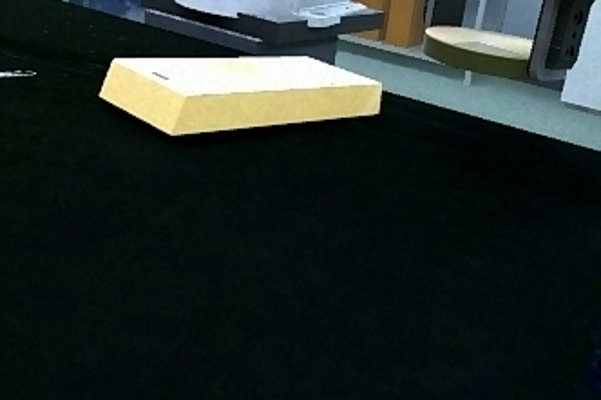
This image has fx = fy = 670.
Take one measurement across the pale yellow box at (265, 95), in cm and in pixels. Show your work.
Real span ≈ 16.7 cm
Edge pixels: (99, 97), (380, 94)
Apparent span = √((380 - 99)² + (97 - 94)²) = 281 px
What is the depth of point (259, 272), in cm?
24.1
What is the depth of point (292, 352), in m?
0.202
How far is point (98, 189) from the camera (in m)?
0.283
